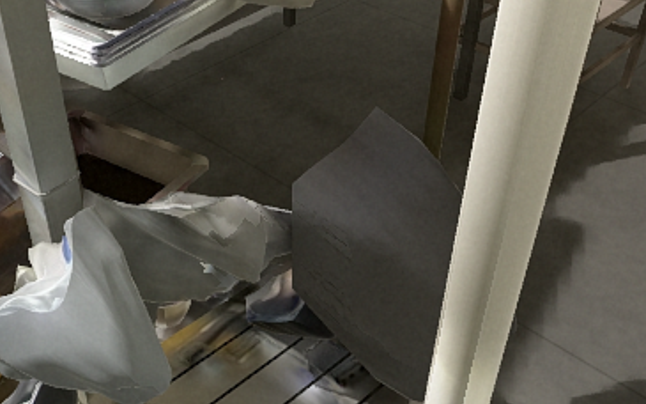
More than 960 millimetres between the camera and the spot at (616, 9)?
Yes.
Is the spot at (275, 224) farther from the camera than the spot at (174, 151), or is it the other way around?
The spot at (174, 151).
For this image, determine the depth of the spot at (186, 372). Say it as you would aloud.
One thousand seventy-seven millimetres.
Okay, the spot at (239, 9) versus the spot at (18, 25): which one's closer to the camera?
The spot at (18, 25).
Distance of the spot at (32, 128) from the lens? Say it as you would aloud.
Seven hundred one millimetres.
